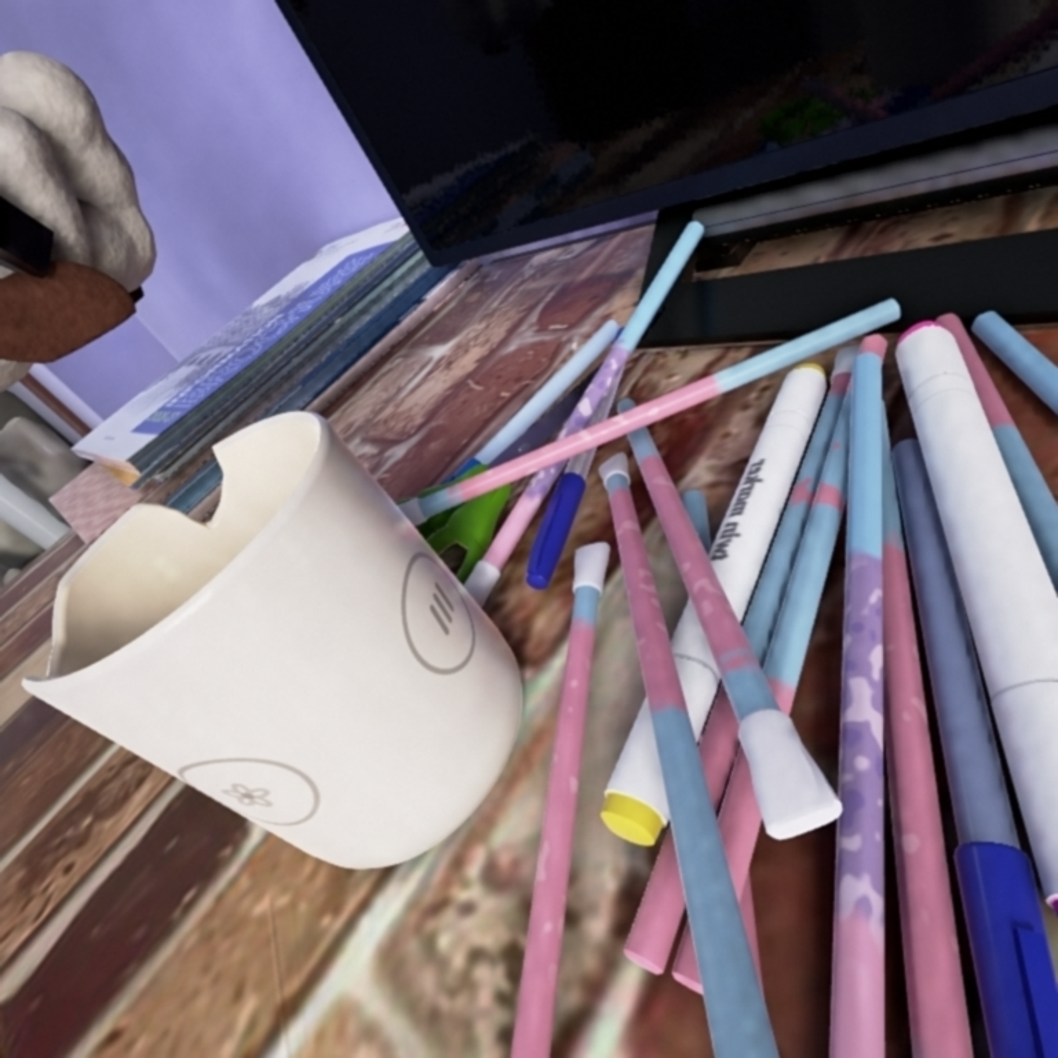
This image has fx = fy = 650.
What is the true 3D distance from the brochure at pixel x=145, y=441 to the pencil at pixel x=861, y=824? Answer: 40.9 cm
how long the white cup at pixel x=390, y=672 is? Answer: 11.1 cm
Which is farther out, the white cup at pixel x=390, y=672 or the brochure at pixel x=145, y=441? Answer: the brochure
How far from the camera would you say the white marker at pixel x=1020, y=587 is? Answer: 11.7 cm
